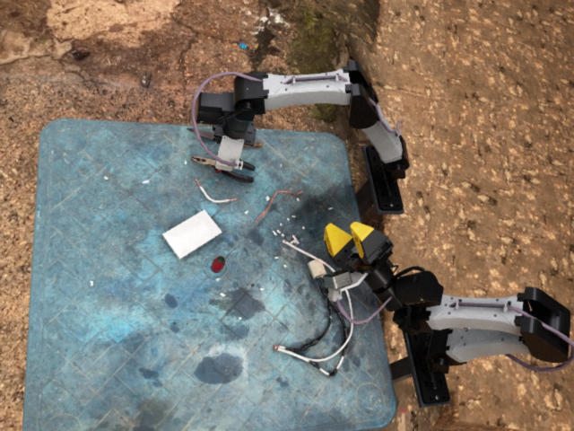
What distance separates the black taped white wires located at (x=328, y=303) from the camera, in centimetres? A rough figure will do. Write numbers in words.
one hundred thirty-three centimetres
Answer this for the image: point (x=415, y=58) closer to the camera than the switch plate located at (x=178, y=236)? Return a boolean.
false
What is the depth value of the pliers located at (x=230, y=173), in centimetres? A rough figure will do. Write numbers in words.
one hundred forty centimetres
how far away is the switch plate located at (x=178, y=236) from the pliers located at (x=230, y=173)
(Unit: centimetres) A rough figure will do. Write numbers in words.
twenty-two centimetres
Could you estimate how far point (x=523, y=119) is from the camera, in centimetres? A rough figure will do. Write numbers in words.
two hundred forty-nine centimetres
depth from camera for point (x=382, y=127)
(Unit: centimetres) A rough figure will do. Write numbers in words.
one hundred twenty-seven centimetres
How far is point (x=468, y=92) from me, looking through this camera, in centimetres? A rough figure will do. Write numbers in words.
two hundred forty-six centimetres
